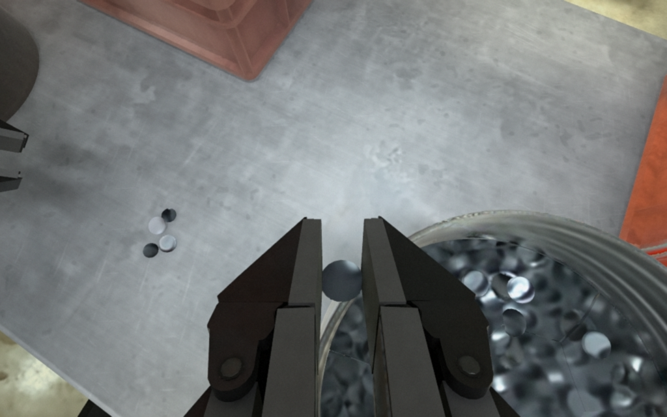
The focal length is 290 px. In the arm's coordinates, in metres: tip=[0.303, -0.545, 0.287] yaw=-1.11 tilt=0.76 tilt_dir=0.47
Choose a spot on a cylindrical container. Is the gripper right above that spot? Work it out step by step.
Cylindrical container: pixel (628, 269)
Spot straight below the gripper: (338, 274)
Offset right in the picture ≈ 0.154 m
Offset up in the picture ≈ -0.002 m
Picture right, in the arm's axes = (cos(yaw), sin(yaw)) = (cos(-1.11), sin(-1.11)) = (0.445, -0.896)
Picture up, in the arm's axes = (-sin(yaw), cos(yaw)) = (0.896, 0.445)
Move = offset right · picture right + offset up · picture up = 0.154 · (0.445, -0.896) + (-0.002) · (0.896, 0.445) = (0.067, -0.139) m
Goal = tip + move = (0.303, -0.545) + (0.067, -0.139) = (0.370, -0.684) m
Distance to move = √(0.067² + (-0.139)²) = 0.154 m
Lined up (within 0.02 m)? 0.154 ≥ 0.02, so no
